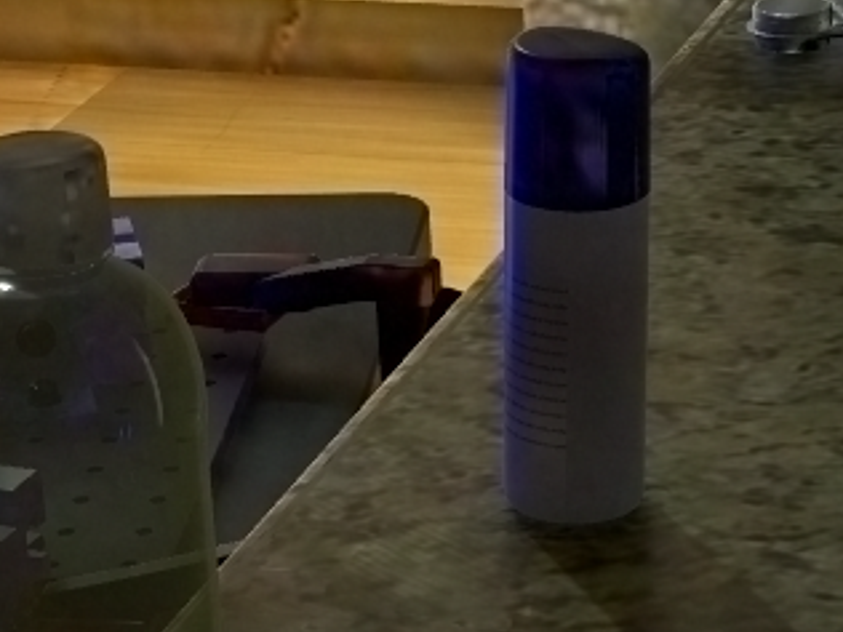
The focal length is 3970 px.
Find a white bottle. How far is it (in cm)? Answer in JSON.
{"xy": [561, 308], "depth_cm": 96.7}
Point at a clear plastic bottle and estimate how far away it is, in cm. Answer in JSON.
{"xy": [46, 465], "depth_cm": 77.2}
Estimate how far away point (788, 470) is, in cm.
102.0
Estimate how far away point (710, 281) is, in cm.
114.5
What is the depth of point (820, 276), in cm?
114.4
